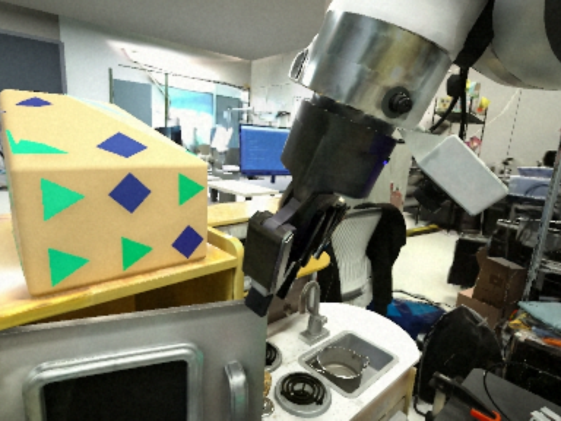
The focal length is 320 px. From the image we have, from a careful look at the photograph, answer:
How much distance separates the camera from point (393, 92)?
7.44 inches

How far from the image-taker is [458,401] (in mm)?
582

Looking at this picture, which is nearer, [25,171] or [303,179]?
[303,179]

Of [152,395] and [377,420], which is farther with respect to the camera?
[377,420]

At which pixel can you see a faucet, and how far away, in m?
(316, 294), 0.970 m

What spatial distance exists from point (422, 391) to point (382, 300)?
0.423 metres

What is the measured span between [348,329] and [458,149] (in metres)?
1.003

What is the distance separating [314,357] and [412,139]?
2.886ft

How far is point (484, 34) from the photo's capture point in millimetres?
195

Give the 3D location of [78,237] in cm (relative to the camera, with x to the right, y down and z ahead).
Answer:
(-18.3, 2.4, 28.6)

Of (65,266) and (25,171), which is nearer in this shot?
(25,171)

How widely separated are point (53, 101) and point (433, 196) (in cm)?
33.6

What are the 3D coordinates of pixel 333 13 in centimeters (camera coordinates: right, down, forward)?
(3.2, -11.8, 19.6)

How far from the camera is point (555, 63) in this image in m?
0.162

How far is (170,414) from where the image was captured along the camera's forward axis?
320 millimetres

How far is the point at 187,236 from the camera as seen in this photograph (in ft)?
1.186

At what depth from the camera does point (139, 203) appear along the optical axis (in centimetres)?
31.7

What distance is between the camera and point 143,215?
323mm

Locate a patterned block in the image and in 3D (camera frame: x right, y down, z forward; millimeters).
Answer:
[69,196], at (-183, -12, 274)
